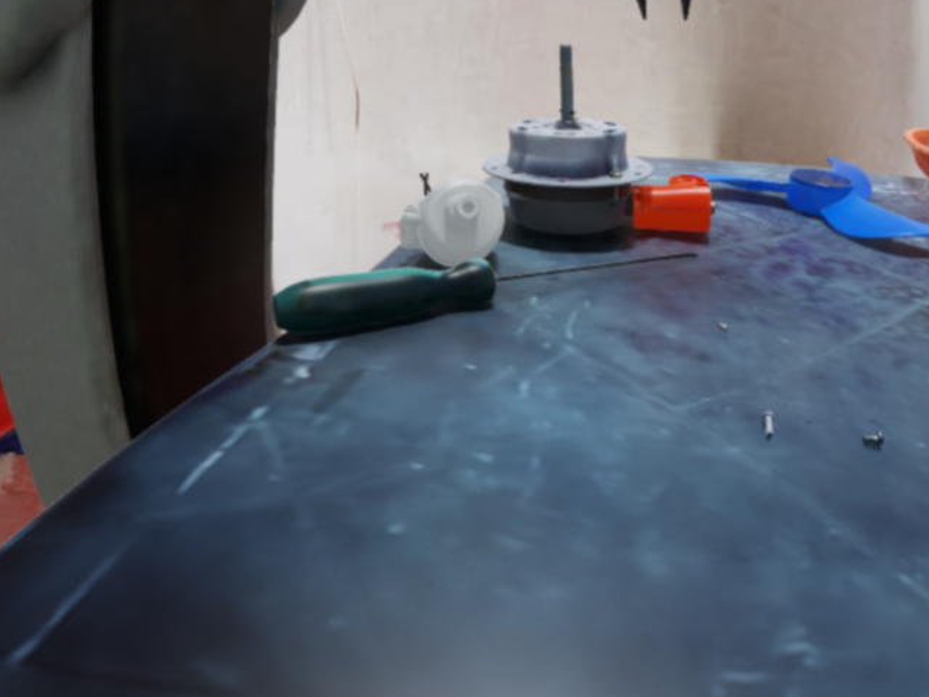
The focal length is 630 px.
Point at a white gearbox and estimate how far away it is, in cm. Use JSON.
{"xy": [454, 223], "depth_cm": 27.8}
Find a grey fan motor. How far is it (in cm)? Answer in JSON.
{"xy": [578, 191], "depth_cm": 31.3}
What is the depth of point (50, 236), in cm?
31.3
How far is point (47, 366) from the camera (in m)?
0.363
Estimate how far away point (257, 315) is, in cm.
48.9
